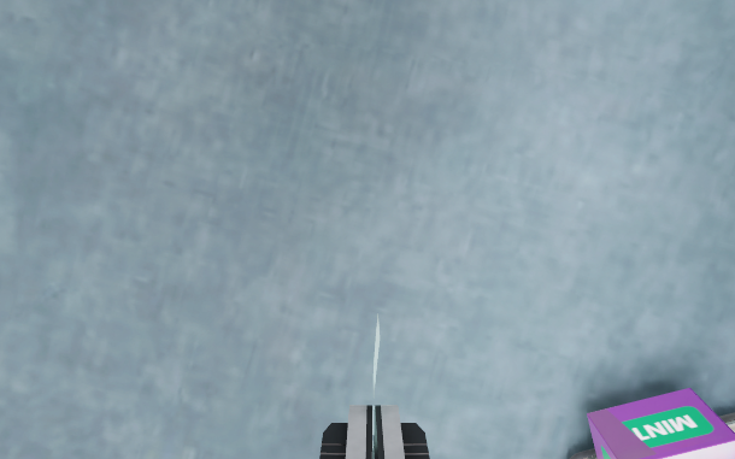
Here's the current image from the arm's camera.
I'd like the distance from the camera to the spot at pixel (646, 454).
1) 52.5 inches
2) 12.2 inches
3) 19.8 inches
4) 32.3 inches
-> 2
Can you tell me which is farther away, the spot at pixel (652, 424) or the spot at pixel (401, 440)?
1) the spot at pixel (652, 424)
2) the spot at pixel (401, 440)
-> 1
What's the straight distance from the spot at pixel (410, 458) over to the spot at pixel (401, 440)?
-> 0.2 inches
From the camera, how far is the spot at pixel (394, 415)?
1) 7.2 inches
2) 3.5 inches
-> 1
